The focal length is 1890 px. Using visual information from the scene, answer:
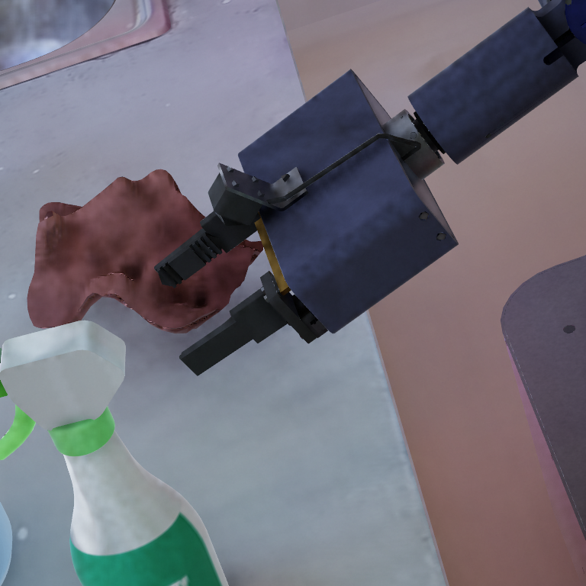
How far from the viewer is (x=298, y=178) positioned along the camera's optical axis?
3.410 feet

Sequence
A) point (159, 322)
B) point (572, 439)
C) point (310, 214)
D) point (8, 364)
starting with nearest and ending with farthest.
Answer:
point (8, 364)
point (310, 214)
point (159, 322)
point (572, 439)

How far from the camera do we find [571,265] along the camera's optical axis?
196.6 centimetres

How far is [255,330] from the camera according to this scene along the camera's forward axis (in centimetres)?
102.4

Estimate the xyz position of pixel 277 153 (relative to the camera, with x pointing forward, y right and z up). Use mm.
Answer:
(1073, -9, 79)

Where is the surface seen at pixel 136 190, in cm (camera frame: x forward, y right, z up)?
(126.2, -10.4, 6.9)

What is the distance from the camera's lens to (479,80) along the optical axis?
1009mm

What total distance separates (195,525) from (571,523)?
0.835 metres

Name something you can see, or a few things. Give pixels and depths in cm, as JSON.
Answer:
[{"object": "metal sink", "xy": [106, 38], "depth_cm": 166.9}, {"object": "spray bottle", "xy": [174, 550], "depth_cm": 101.8}]

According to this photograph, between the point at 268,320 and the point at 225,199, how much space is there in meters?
0.070

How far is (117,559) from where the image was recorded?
3.318 ft

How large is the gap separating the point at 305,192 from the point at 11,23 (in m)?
1.057

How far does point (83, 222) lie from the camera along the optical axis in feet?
4.189

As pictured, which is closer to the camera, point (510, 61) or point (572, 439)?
point (510, 61)

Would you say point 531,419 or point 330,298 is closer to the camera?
point 330,298

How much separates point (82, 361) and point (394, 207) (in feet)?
0.585

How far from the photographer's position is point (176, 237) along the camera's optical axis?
1268mm

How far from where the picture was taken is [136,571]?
101.6 cm
